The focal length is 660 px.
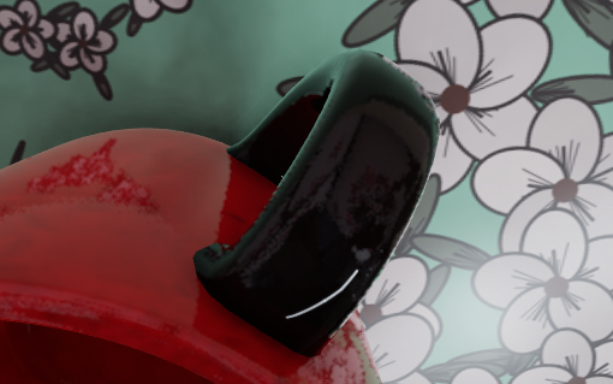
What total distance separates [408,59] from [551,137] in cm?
3.5

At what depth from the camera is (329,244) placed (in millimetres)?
62

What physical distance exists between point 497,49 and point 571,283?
58mm

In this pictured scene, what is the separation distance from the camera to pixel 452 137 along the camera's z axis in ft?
0.462

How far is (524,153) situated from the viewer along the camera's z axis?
0.142 meters

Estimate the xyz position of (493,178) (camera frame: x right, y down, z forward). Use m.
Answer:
(0.041, -0.003, 0.144)

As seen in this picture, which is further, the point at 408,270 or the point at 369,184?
the point at 408,270

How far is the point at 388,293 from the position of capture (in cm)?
15.4

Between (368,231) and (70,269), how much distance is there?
0.028 meters

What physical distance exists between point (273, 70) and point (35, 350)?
0.081m

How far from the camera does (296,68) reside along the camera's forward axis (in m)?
0.136

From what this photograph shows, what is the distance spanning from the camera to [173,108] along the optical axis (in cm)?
13.9

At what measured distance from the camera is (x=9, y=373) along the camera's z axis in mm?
140

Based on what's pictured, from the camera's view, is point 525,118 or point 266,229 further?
point 525,118

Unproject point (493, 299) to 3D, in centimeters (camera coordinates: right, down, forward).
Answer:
(4.4, 2.5, 15.4)

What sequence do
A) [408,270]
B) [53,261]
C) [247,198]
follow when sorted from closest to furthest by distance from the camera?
[53,261]
[247,198]
[408,270]

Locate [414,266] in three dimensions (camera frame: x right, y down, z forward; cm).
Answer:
(2.5, 1.7, 15.1)

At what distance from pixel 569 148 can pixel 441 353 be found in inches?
2.24

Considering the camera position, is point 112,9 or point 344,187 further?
point 112,9

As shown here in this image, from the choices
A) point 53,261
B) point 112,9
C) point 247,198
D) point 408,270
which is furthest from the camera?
point 408,270

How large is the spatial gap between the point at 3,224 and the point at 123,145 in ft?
0.127

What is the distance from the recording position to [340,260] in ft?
0.205

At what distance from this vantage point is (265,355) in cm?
6.2
